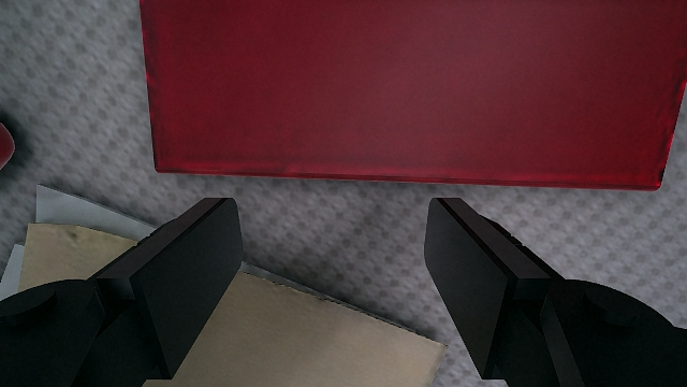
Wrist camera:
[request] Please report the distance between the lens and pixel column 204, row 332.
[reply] 5.0 in
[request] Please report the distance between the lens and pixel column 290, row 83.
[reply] 4.1 in
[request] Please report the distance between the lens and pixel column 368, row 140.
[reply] 4.3 in
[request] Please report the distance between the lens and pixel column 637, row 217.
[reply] 5.1 in
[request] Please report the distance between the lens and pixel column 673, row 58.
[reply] 4.1 in
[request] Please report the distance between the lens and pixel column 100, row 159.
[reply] 4.8 in
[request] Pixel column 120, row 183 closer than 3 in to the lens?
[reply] no
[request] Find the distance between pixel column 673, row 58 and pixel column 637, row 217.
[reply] 2.7 in
